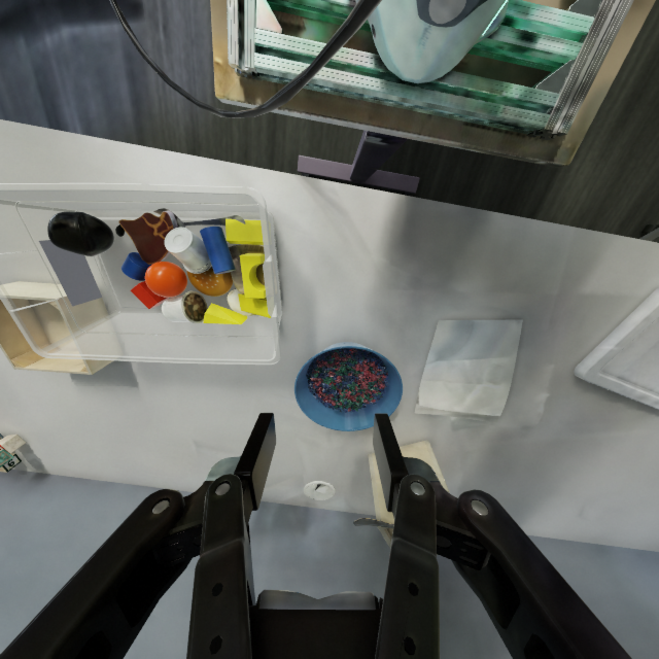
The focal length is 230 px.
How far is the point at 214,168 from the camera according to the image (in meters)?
0.31

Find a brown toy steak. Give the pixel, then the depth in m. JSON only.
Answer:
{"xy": [152, 244], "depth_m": 0.325}

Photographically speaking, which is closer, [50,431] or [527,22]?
[527,22]

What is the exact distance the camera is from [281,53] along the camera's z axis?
12.89 inches

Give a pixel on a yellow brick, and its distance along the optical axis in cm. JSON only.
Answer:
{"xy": [234, 229], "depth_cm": 31.3}

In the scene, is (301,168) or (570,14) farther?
(301,168)

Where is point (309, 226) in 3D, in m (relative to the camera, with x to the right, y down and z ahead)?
(-0.029, -0.148, 0.334)

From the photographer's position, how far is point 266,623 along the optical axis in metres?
0.06

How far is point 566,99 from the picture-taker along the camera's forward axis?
33.3cm

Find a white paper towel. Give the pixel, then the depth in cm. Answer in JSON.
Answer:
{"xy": [453, 382], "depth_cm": 44.3}

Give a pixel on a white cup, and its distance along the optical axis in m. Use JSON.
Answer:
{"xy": [196, 256], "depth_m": 0.307}

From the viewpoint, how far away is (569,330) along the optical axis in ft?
1.28

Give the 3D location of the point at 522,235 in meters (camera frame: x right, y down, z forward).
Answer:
(0.274, -0.134, 0.331)

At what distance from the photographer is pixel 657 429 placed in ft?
1.58

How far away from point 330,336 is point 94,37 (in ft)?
5.69

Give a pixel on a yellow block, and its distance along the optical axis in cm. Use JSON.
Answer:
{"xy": [248, 266], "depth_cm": 31.8}

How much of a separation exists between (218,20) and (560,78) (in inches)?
19.28

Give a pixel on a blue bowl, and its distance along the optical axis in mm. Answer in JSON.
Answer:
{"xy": [346, 421], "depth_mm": 427}

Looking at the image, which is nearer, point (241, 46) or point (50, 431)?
point (241, 46)

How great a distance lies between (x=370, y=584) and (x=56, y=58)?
2273 mm

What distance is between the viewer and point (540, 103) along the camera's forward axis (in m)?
0.34

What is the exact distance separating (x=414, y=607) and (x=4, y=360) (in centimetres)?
77.1

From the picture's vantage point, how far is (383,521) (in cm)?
41.8
